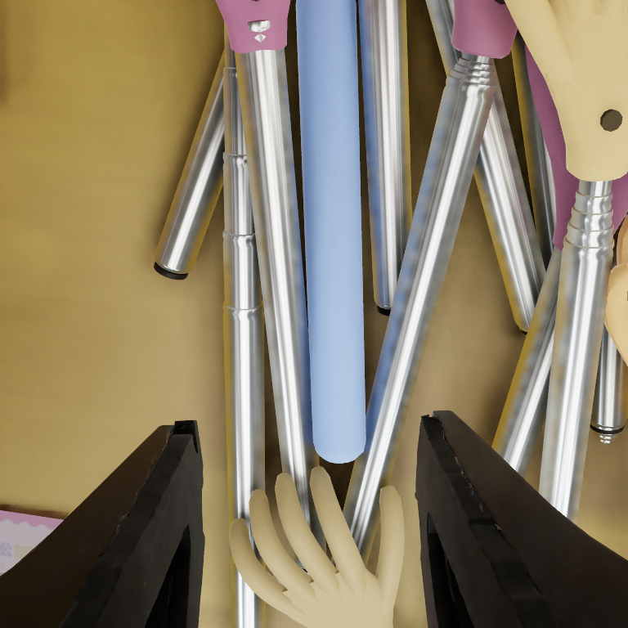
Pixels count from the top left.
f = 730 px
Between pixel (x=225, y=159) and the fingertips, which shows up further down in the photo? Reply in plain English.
In the photo, the fingertips appear further down.
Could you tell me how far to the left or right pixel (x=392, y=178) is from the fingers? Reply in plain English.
Should be 1.9 cm to the right.
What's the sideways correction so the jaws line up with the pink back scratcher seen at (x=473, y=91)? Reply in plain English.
My estimate is 3.2 cm to the right.
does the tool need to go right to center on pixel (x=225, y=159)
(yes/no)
No
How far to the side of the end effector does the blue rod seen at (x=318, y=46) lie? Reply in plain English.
About 0.3 cm to the right, I think.
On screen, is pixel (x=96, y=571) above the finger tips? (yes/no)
No.
